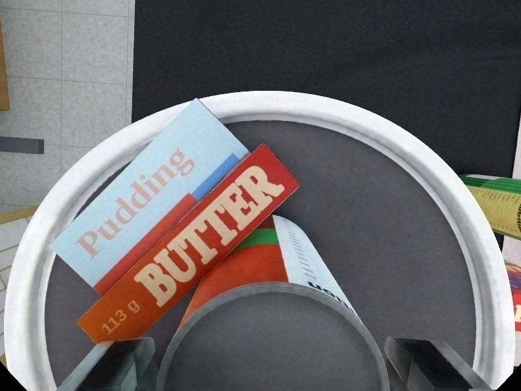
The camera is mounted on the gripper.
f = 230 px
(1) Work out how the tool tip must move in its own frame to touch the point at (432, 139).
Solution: Right: 23.0 cm, up: 8.8 cm, forward: 23.8 cm.
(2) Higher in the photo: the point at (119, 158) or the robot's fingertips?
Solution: The point at (119, 158).
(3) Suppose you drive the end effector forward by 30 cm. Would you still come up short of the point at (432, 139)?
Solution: No.
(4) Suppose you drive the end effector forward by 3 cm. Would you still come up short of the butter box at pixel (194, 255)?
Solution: No.
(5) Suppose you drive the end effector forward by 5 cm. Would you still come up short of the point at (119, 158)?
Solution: Yes.
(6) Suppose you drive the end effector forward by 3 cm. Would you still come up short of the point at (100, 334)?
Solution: No.
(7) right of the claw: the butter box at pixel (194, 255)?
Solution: No.
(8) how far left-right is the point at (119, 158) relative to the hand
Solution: Left: 8.8 cm.
